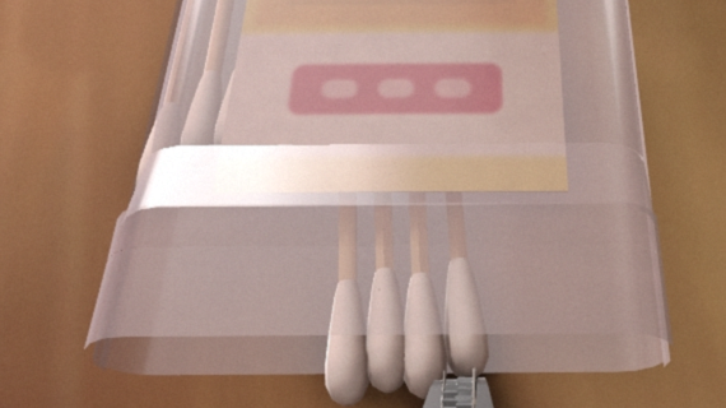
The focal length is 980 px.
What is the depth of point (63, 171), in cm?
12.4
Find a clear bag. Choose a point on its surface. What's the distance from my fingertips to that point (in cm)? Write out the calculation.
Where the fingertips would meet: pixel (455, 367), depth ≈ 10.5 cm
Clear bag: pixel (333, 160), depth ≈ 11.4 cm
Ahead = object depth − fingertip depth = 11.4 − 10.5 = 0.9 cm
Right of the fingertips ≈ -1.4 cm
Down from the fingertips ≈ -2.2 cm
Straight-line distance = √(ahead² + right² + down²) = √(0.9² + (-1.4)² + (-2.2)²) = 2.8 cm
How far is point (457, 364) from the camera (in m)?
0.103
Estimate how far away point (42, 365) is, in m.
0.109
